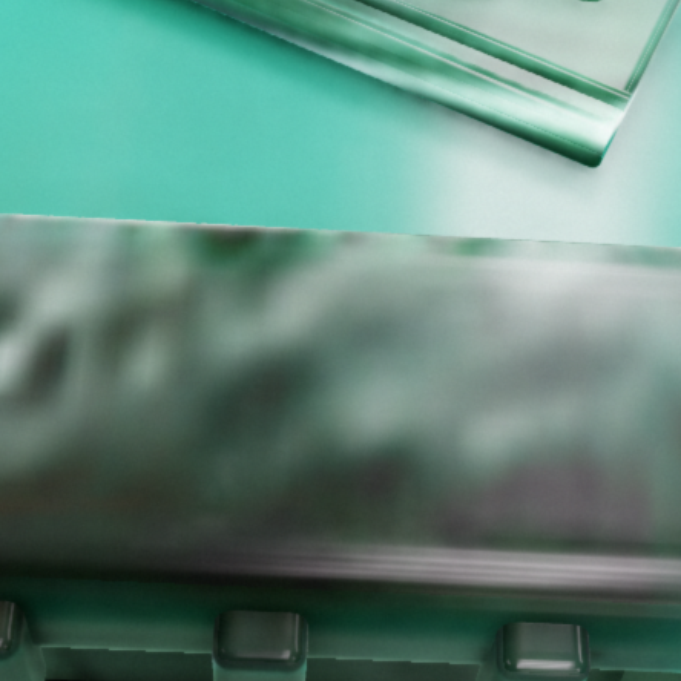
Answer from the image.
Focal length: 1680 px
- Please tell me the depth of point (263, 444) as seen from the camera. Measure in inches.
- About 2.2 inches.
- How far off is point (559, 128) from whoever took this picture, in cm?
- About 14.2 centimeters.
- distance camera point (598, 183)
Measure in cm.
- About 14.4 centimeters.
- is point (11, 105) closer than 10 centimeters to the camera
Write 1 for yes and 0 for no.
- 0
